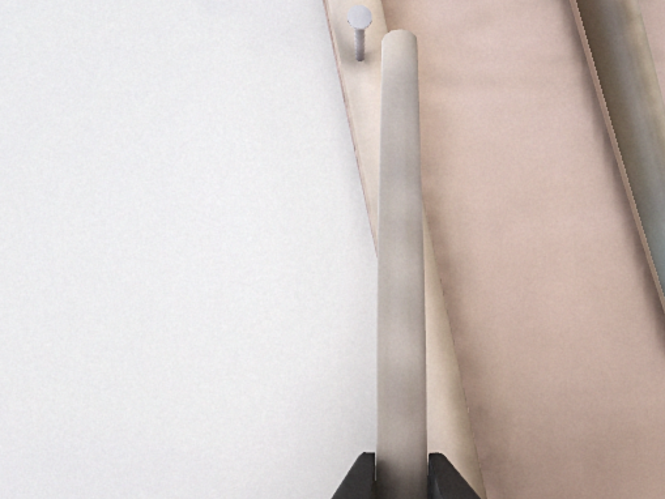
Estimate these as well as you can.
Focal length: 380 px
1. Say the depth of pixel (549,144). (in cm) Answer in JSON.
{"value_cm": 14.5}
2. How far is pixel (549,144) away from the wooden stick located at (392,473) in cm? Answer in JSON.
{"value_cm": 13.7}
3. What's the distance to pixel (660,369) from the camera position in cm? Answer in JSON.
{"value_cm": 12.9}
4. Work out which of the wooden stick located at (392,473) and pixel (422,71) is closer to the camera. Answer in JSON.
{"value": "wooden stick located at (392,473)"}
5. Could you tell me how far apart pixel (660,369) and pixel (422,71) really are in cm? Answer in JSON.
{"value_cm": 15.1}
6. Range to pixel (395,222) in cm? Answer in JSON.
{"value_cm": 7.7}
7. From this vantage point, how far off is pixel (421,370) in cm? Answer in JSON.
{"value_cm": 7.4}
